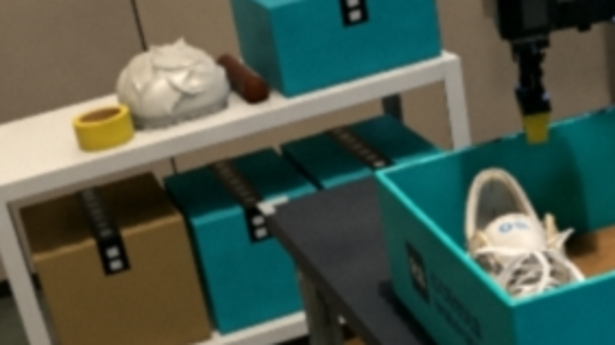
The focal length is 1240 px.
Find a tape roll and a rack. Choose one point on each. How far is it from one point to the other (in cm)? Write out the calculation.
Tape roll: at (97, 123), depth ≈ 217.8 cm
Rack: at (49, 158), depth ≈ 222.6 cm
Difference in the image plane ≈ 10.8 cm
Depth difference = 222.6 - 217.8 = 4.8 cm
Straight-line distance = sqrt(difference in the image plane^2 + depth difference^2) = sqrt(10.8^2 + 4.8^2) = 11.8 cm
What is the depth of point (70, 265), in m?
2.268
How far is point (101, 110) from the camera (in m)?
2.256
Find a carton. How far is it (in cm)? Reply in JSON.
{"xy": [280, 25], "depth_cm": 219.3}
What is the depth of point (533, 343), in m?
1.005
